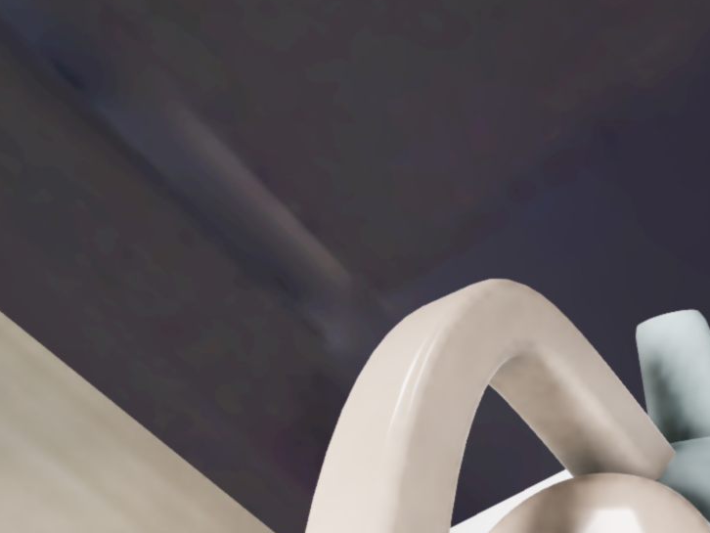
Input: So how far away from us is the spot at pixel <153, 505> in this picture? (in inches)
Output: 9.7 in.
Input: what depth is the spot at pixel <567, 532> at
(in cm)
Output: 12.1 cm.
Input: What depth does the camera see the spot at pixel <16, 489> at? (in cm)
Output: 21.2 cm.
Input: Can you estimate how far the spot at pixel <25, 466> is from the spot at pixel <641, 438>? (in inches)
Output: 6.3 in.
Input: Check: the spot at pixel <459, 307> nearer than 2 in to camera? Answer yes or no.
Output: No.
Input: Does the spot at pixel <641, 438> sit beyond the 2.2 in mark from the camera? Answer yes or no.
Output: Yes.
